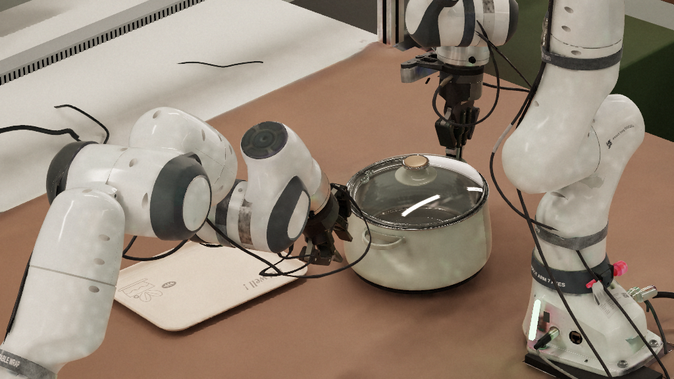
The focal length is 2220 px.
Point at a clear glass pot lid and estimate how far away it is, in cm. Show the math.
Location: (434, 197)
Edge pixels: (348, 190), (485, 190)
Span in pixels = 485 - 348 = 137 px
Actual span ≈ 22.6 cm
Distance = focal length × actual span / span in pixels = 2220 × 22.6 / 137 = 366.2 cm
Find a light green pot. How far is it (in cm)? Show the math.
Location: (403, 271)
Edge pixels: (355, 273), (490, 219)
Span in pixels = √((490 - 355)² + (273 - 219)²) = 145 px
Actual span ≈ 24.1 cm
Distance = focal length × actual span / span in pixels = 2220 × 24.1 / 145 = 369.0 cm
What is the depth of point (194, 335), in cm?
357.6
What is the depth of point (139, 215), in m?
2.760
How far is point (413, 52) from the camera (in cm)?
454.8
